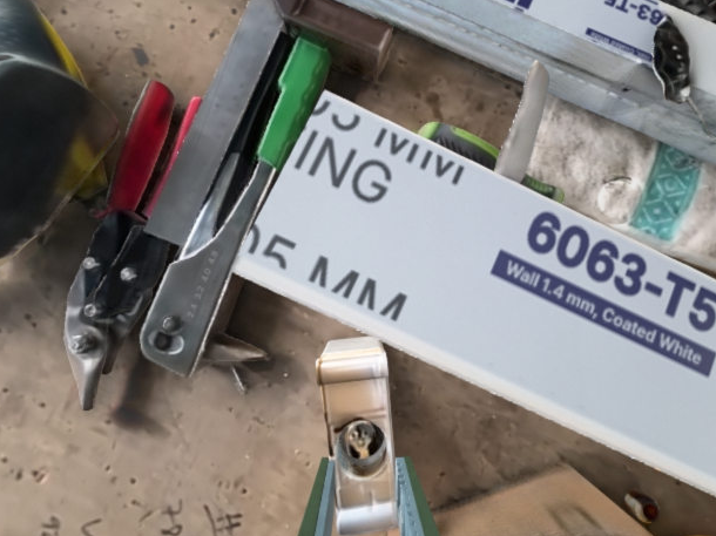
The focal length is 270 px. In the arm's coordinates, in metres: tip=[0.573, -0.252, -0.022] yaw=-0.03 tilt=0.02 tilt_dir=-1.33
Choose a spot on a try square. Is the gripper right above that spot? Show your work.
Try square: pixel (230, 90)
Going straight down, the gripper lands at: (364, 444)
Error right in the picture ~ -0.096 m
Error up in the picture ~ 0.232 m
Picture right, in the arm's axes = (cos(yaw), sin(yaw)) = (cos(-0.03), sin(-0.03)) = (1.000, -0.030)
Picture up, in the arm's axes = (-sin(yaw), cos(yaw)) = (0.030, 1.000)
Move = error right * picture right + error up * picture up = -0.096 * (1.000, -0.030) + 0.232 * (0.030, 1.000) = (-0.089, 0.235) m
Target = tip + move = (0.573, -0.252) + (-0.089, 0.235) = (0.484, -0.017) m
Length of the move = sqrt((-0.089)**2 + 0.235**2) = 0.251 m
Lined up (within 0.02 m)? 0.251 >= 0.02, so no
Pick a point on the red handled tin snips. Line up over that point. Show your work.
Red handled tin snips: pixel (108, 311)
Going straight down, the gripper lands at: (364, 444)
Error right in the picture ~ -0.174 m
Error up in the picture ~ 0.077 m
Picture right, in the arm's axes = (cos(yaw), sin(yaw)) = (cos(-0.03), sin(-0.03)) = (1.000, -0.030)
Picture up, in the arm's axes = (-sin(yaw), cos(yaw)) = (0.030, 1.000)
Move = error right * picture right + error up * picture up = -0.174 * (1.000, -0.030) + 0.077 * (0.030, 1.000) = (-0.172, 0.082) m
Target = tip + move = (0.573, -0.252) + (-0.172, 0.082) = (0.401, -0.170) m
Length of the move = sqrt((-0.172)**2 + 0.082**2) = 0.191 m
Lined up before the move (within 0.02 m)? 0.191 >= 0.02, so no
